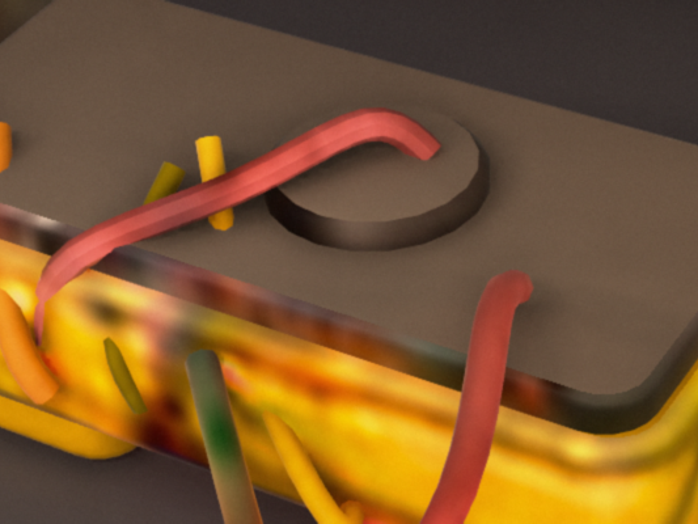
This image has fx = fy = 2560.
The z-distance from the camera to pixel (527, 275) is 17.0 inches.
Pixel (422, 88) sits 19.4 inches from the camera.
From the viewpoint of this photo, pixel (241, 461) is 17.0 inches away.
